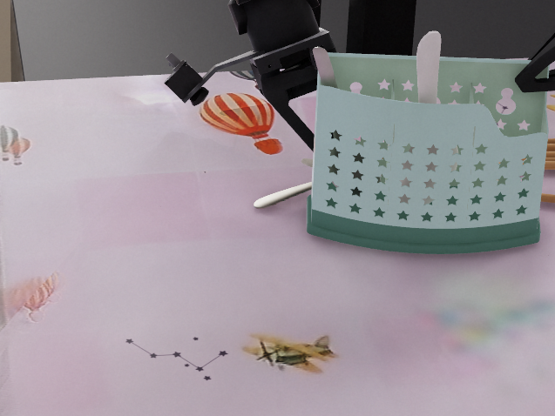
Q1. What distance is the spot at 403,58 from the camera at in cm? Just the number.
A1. 244

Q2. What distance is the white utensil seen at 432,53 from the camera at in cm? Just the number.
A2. 236

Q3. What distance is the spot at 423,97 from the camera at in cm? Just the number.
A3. 239

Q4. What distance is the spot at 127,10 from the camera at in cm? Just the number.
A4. 320

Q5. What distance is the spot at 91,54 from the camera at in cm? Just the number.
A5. 312

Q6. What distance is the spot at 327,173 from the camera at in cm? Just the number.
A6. 245

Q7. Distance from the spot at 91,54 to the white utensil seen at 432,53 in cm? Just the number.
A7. 82

